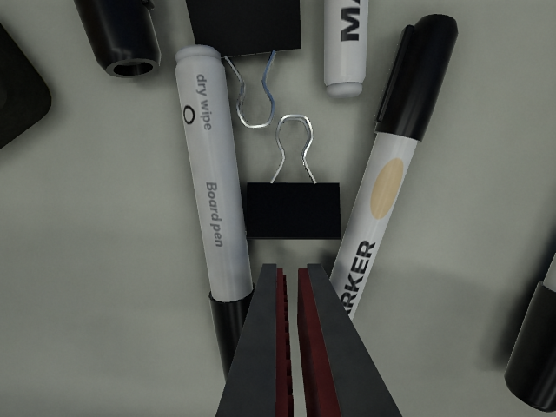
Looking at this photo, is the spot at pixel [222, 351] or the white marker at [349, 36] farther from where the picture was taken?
the spot at pixel [222, 351]
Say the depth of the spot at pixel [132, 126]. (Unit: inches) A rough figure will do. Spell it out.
four inches
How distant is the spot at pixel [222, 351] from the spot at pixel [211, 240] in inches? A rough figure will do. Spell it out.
two inches
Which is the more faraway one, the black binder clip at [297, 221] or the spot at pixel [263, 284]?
the black binder clip at [297, 221]
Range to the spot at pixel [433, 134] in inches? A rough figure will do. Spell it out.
four inches
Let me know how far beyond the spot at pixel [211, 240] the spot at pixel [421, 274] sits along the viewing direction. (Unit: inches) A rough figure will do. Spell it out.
one inch
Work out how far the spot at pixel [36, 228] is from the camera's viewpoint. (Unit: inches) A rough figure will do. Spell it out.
four inches
